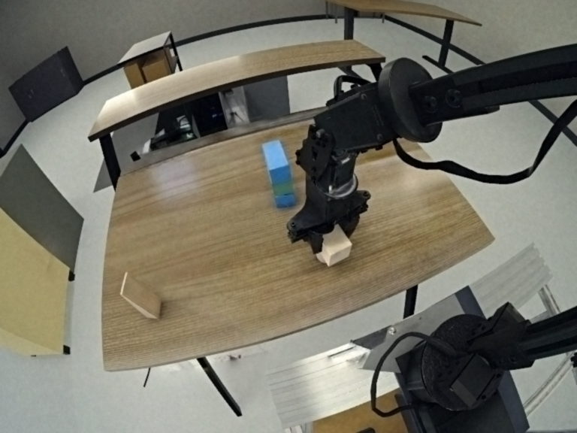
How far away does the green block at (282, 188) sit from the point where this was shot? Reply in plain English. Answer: The green block at (282, 188) appears at a camera distance of 380 millimetres.
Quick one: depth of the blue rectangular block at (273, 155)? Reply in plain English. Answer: The range from the camera to the blue rectangular block at (273, 155) is 355 millimetres.
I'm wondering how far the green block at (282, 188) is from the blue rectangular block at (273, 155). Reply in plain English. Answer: As the crow flies, the blue rectangular block at (273, 155) to the green block at (282, 188) is 50 millimetres.
